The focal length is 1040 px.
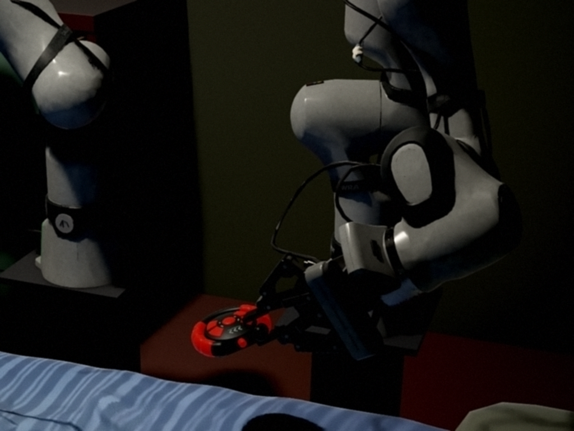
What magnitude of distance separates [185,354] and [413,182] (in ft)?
4.58

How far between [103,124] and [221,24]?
82.9 centimetres

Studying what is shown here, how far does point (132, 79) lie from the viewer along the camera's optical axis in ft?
7.47

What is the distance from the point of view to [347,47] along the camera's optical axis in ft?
7.91

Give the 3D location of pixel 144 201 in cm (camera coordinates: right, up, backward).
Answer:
(-25.1, 2.4, -183.5)

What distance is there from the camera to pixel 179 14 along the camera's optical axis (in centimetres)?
247.3

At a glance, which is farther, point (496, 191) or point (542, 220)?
point (542, 220)

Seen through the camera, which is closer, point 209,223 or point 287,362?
point 287,362

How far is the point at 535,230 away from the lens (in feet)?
7.96

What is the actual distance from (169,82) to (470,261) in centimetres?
145.0

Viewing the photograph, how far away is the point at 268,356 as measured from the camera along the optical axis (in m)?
2.46

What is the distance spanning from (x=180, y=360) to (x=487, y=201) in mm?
1423

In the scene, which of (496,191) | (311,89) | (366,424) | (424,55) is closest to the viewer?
(496,191)

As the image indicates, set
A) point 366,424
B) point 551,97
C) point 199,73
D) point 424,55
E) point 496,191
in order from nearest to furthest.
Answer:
point 496,191, point 424,55, point 366,424, point 551,97, point 199,73

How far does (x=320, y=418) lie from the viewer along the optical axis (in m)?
1.41

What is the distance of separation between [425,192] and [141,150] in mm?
1316

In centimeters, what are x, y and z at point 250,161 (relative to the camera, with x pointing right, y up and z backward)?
(-9.1, 13.4, -258.7)

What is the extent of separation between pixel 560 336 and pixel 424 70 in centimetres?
137.2

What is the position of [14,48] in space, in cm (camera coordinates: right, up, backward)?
(-41.8, 25.6, -160.5)

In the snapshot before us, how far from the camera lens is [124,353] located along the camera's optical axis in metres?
1.90

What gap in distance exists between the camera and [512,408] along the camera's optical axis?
138.5 cm

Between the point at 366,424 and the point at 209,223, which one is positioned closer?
the point at 366,424

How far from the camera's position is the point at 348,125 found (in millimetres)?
1501
